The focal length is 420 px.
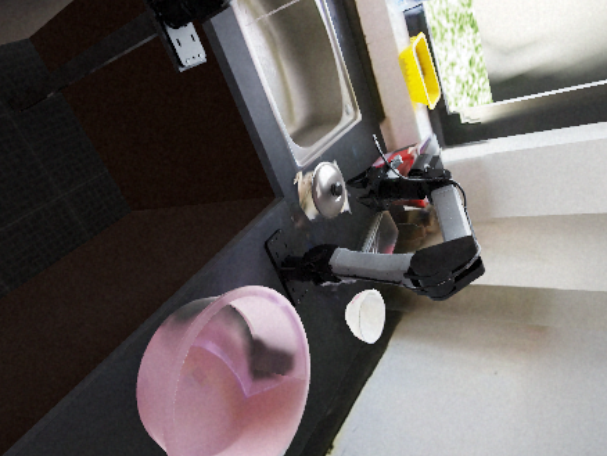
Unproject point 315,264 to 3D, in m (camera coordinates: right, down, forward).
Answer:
(0.027, 0.083, 0.971)

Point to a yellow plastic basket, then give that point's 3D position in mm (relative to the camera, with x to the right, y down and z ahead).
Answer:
(421,92), at (375, -431, 1338)

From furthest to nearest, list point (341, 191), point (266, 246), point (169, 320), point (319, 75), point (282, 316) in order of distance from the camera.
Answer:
1. point (319, 75)
2. point (341, 191)
3. point (266, 246)
4. point (282, 316)
5. point (169, 320)

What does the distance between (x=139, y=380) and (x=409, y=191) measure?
0.706 metres

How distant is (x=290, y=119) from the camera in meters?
1.410

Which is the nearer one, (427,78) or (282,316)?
(282,316)

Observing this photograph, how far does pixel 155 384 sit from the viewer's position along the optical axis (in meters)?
0.687

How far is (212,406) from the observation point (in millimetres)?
870

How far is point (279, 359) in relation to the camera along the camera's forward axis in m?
0.937

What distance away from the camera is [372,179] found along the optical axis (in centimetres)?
105.9

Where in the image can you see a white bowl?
(370, 302)

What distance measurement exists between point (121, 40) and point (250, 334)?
0.705m

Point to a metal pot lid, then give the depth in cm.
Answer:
(329, 196), 117.5 cm

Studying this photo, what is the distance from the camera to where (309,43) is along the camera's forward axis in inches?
51.68

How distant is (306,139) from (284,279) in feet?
1.493

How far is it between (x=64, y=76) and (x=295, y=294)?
2.702ft

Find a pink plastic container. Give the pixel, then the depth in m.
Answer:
(244, 401), 0.940 m

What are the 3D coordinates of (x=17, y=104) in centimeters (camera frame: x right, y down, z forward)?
(-89.2, -38.4, 127.9)

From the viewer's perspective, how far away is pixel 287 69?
138.7 cm

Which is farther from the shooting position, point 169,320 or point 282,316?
point 282,316

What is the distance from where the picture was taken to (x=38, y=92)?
117.7cm
